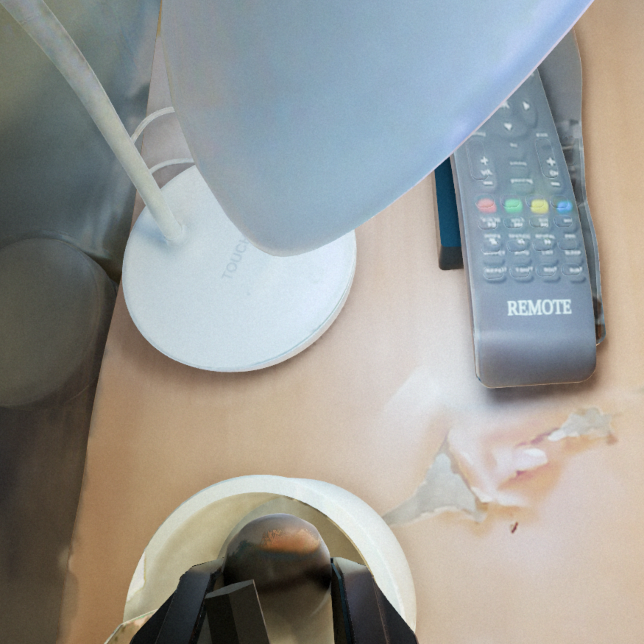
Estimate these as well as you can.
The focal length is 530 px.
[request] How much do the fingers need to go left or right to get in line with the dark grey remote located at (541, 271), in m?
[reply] Around 0.103 metres to the right.
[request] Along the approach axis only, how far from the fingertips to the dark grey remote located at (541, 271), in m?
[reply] About 0.070 metres along the axis.
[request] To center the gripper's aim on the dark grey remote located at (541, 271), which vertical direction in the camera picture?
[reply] Up from the camera's view.
